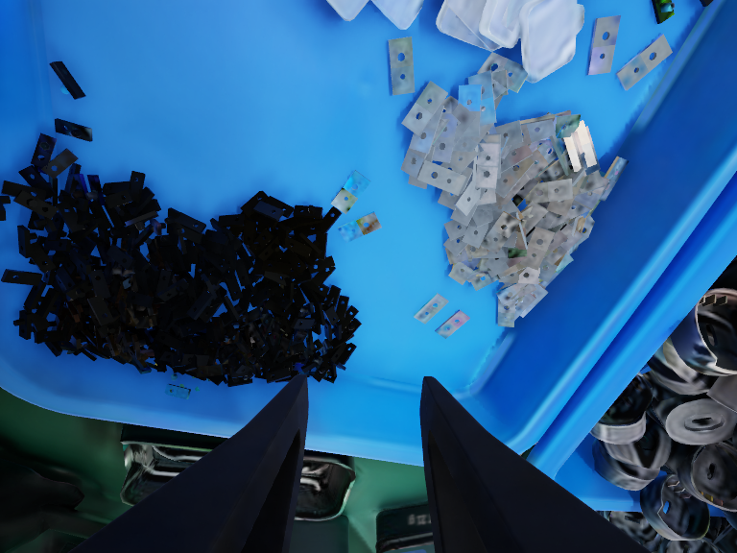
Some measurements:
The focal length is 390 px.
From where the picture was taken, the point at (490,482) is about 6.2 centimeters away.
The camera's distance to the point at (476,286) comes out to 15.6 centimeters.
The scene depth at the point at (643,422) is 17.1 centimeters.
Measured from the camera, the point at (154,36) is 11.0 centimeters away.
The point at (564,234) is at a depth of 14.2 centimeters.
Measured from the camera, the point at (392,202) is 13.9 centimeters away.
The direct distance between the point at (490,482) and the point at (476,286) works out to 10.1 centimeters.
The distance between the lens and the point at (389,158) is 13.1 centimeters.
